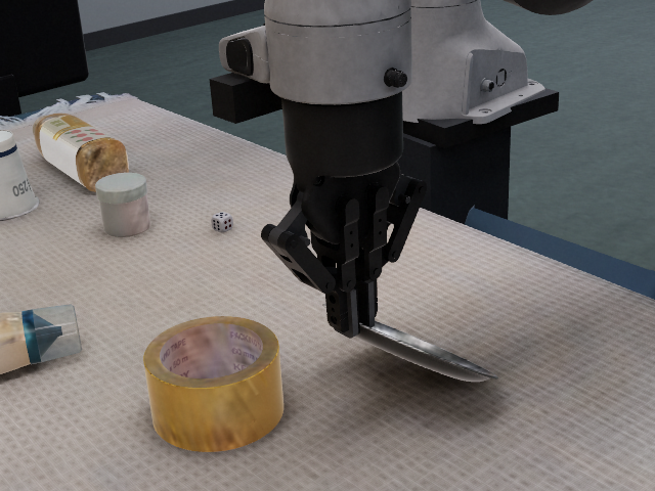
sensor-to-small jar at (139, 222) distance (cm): 103
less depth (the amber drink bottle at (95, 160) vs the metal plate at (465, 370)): metal plate
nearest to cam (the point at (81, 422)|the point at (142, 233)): point at (81, 422)
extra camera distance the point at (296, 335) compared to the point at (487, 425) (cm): 12
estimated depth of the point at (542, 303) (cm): 87
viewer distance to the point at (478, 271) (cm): 92
